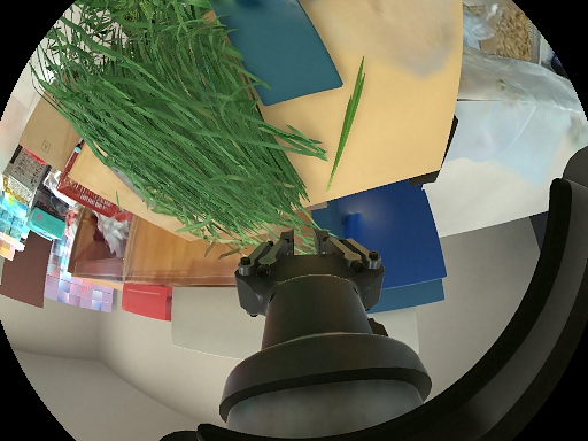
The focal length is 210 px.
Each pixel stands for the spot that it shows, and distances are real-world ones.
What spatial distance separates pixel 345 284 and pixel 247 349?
52.0cm

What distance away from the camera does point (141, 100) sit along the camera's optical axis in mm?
122

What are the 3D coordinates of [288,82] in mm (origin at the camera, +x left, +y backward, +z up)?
(5, -170, 128)

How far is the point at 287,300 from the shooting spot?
83 mm

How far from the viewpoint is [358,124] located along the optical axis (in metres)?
0.233

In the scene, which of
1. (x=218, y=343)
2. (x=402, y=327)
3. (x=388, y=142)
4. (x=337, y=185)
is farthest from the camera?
(x=218, y=343)

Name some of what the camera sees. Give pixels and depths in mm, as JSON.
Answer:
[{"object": "blue rectangular slab", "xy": [310, 69], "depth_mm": 157}, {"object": "green chive stalk", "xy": [356, 92], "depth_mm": 187}]

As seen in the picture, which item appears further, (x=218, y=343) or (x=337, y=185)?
(x=218, y=343)

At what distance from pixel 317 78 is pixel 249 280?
0.586ft

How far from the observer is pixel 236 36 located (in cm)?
12.2

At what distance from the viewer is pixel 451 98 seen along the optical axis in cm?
17.6

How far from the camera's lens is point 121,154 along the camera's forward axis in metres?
0.155

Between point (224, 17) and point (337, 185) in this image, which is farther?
point (337, 185)

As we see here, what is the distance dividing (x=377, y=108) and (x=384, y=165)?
0.380 feet

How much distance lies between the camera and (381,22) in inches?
4.54

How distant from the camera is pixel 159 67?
0.110m

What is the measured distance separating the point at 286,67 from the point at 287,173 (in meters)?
0.146

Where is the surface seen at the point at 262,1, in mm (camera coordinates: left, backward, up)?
(23, -97, 161)
